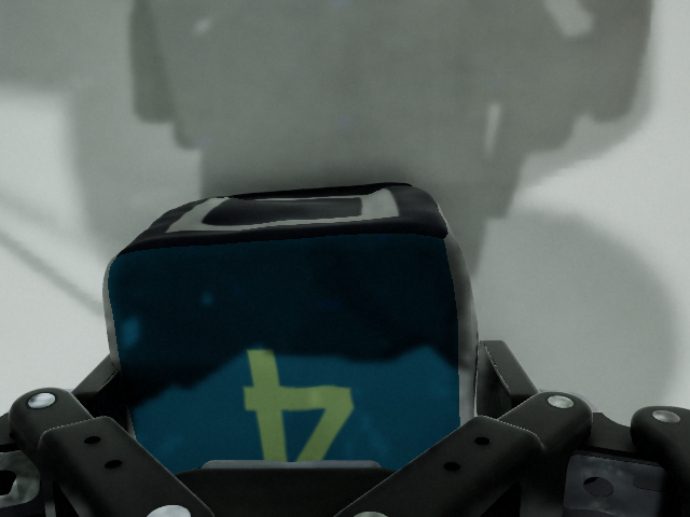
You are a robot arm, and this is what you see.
What depth does the camera see point (31, 251) at?
Answer:
approx. 219mm
What depth does the camera see point (316, 361) at?
Answer:
approx. 138mm
What depth does the camera see point (431, 311) at?
Answer:
approx. 135mm
What depth does the camera see point (504, 334) at?
Answer:
approx. 223mm
What depth does the camera see point (486, 108) at?
Answer:
approx. 206mm
What depth does the camera see point (570, 56) at?
Answer:
approx. 201mm
